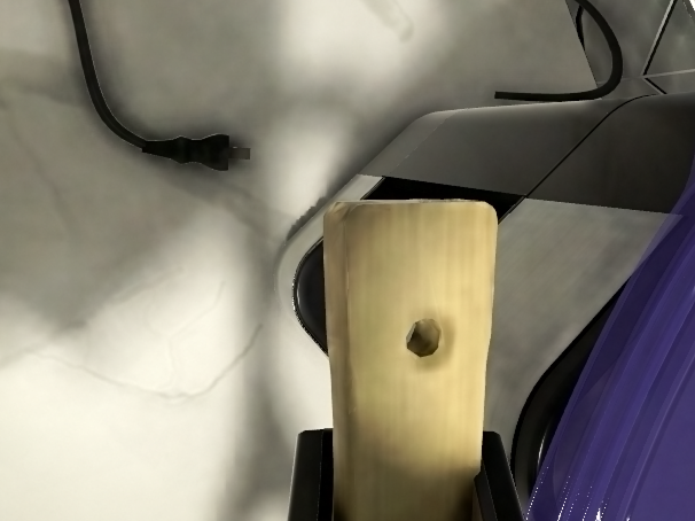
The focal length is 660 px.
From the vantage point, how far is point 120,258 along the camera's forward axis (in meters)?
0.36

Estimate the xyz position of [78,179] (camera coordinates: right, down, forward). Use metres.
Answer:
(-0.139, -0.042, 0.345)

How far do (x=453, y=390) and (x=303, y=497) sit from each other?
2.7 cm

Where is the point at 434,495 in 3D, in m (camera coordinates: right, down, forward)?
(0.013, 0.034, 0.098)

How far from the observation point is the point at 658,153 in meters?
0.20

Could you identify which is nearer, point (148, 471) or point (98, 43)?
point (98, 43)

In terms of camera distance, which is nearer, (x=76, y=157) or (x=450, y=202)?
(x=450, y=202)

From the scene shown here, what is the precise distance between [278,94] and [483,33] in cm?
13.8

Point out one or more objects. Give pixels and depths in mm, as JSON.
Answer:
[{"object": "wooden utensil", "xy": [431, 379], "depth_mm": 95}, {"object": "loose black cord", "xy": [215, 145], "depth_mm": 345}]

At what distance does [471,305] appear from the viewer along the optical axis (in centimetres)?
9.6

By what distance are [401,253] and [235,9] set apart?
0.31 meters

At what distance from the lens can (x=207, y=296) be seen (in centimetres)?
37.8

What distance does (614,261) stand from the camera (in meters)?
0.17

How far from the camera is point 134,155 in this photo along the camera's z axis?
35.2cm

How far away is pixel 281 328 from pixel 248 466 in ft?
0.28

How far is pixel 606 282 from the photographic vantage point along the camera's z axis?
0.17 metres

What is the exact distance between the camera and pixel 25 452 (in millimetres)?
358

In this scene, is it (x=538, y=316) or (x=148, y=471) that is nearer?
(x=538, y=316)
